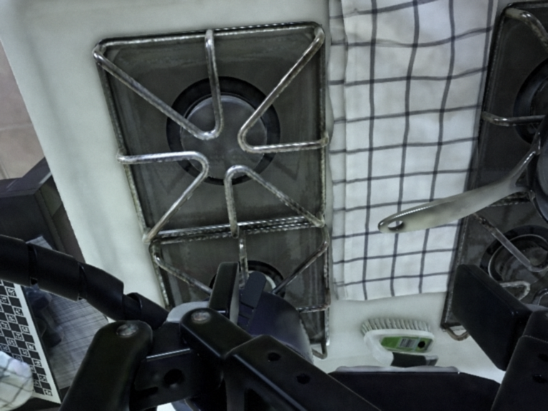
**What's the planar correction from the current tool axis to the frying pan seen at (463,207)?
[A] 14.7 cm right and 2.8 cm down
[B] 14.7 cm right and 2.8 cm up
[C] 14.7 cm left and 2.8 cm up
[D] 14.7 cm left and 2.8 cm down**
A

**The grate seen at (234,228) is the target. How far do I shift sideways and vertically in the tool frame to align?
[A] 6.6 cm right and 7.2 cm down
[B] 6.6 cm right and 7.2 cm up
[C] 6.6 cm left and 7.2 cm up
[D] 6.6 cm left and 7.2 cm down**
D

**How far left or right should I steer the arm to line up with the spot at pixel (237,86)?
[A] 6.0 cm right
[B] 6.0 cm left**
B

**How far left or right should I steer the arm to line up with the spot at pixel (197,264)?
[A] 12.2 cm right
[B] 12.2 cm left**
B

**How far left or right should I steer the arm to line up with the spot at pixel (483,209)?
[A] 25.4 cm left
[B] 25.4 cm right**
B

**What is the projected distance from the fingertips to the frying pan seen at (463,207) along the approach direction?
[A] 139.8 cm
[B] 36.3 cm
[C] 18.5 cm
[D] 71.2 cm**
C

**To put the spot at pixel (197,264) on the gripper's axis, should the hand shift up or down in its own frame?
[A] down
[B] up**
A

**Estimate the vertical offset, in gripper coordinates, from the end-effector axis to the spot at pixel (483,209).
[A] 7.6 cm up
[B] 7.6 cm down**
B

